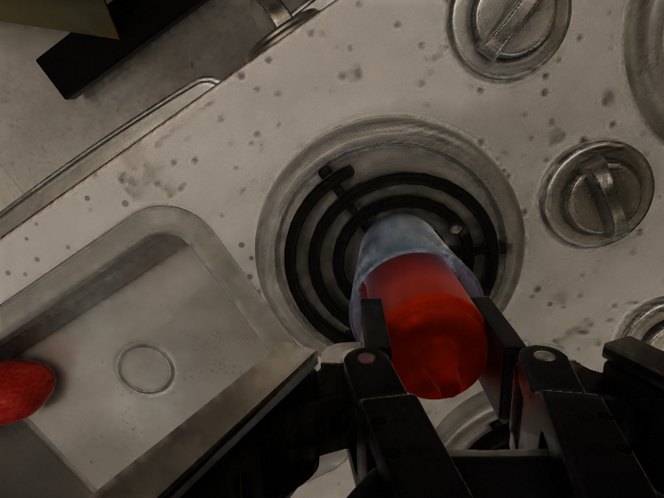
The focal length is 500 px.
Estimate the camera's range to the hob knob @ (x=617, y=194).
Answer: 22.7 cm
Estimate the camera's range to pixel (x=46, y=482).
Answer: 36.4 cm
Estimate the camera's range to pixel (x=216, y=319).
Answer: 34.5 cm
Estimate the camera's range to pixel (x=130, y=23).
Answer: 69.0 cm
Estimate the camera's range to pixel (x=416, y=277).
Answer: 15.9 cm
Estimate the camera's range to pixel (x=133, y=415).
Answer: 37.1 cm
